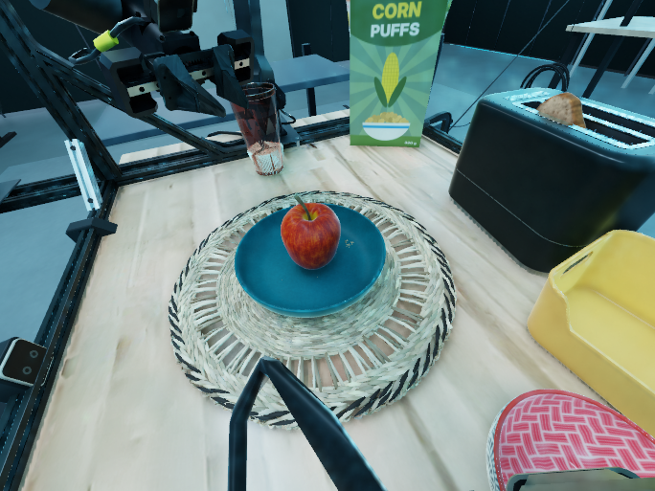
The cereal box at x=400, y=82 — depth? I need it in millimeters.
around 528 millimetres
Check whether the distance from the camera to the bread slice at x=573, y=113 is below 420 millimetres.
yep
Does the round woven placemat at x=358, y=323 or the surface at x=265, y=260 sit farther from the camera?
the surface at x=265, y=260
